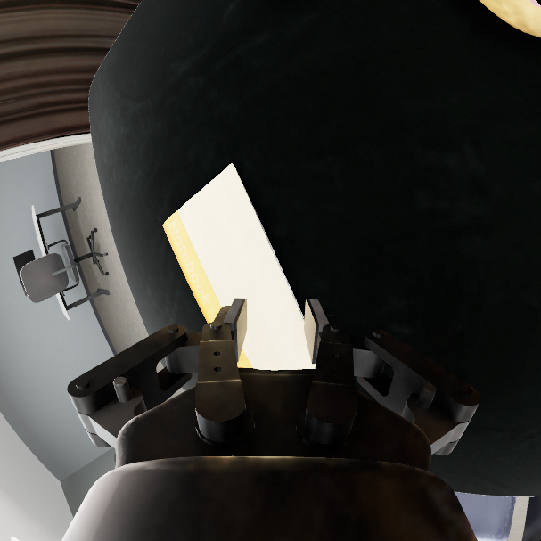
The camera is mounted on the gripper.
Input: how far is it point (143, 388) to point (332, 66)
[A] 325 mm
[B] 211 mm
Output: B
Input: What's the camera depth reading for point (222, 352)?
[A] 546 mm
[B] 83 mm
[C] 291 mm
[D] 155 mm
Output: B
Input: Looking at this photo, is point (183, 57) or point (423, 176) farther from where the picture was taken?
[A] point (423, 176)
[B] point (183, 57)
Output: B
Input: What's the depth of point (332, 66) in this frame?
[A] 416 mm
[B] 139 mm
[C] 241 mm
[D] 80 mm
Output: B
